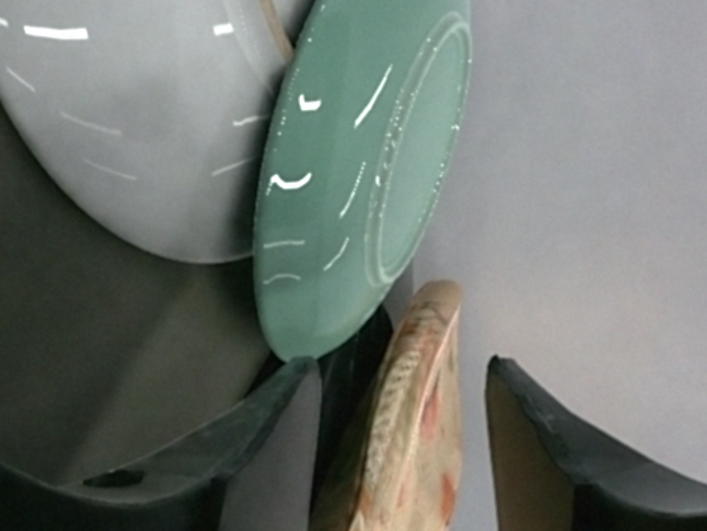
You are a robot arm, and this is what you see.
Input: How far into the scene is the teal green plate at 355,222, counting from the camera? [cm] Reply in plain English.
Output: The distance between the lens and the teal green plate at 355,222 is 16.6 centimetres.
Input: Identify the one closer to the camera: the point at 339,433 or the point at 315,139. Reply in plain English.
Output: When the point at 339,433 and the point at 315,139 are compared by distance to the camera, the closer is the point at 315,139.
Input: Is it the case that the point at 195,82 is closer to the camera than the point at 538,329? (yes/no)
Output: yes
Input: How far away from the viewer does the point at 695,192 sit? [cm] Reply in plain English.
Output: The z-distance from the camera to the point at 695,192 is 27.4 centimetres.
